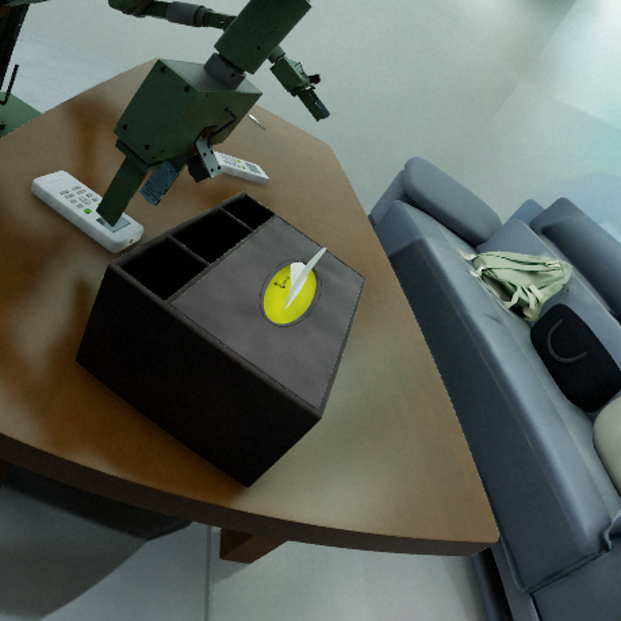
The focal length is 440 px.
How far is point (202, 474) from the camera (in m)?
0.294
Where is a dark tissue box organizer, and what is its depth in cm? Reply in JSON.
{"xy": [210, 333], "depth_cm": 26.1}
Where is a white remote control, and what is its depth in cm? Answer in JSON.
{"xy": [83, 209], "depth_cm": 42.5}
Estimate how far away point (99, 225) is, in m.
0.420
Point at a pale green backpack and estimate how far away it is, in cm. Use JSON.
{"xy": [514, 276], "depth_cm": 145.5}
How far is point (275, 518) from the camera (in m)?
0.295
